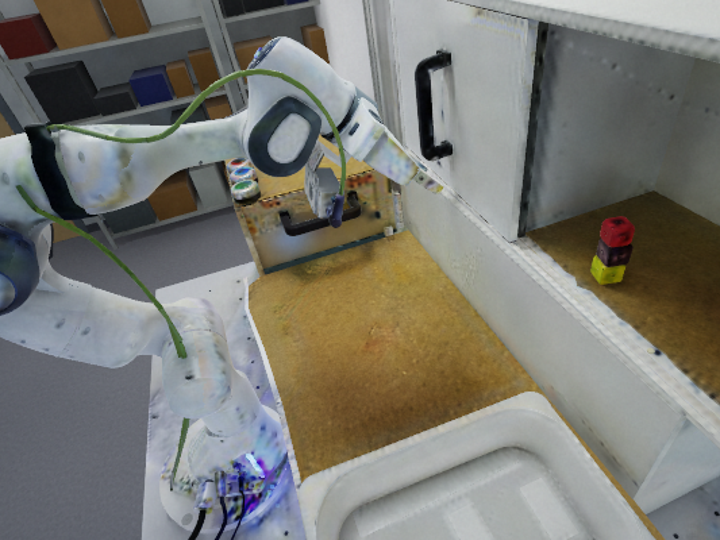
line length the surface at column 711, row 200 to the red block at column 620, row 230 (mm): 282
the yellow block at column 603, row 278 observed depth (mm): 669
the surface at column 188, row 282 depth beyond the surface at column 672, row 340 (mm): 1031
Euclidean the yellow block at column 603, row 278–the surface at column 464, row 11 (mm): 486
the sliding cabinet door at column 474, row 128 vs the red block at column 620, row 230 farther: sliding cabinet door
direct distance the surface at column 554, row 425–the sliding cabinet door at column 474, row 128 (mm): 523
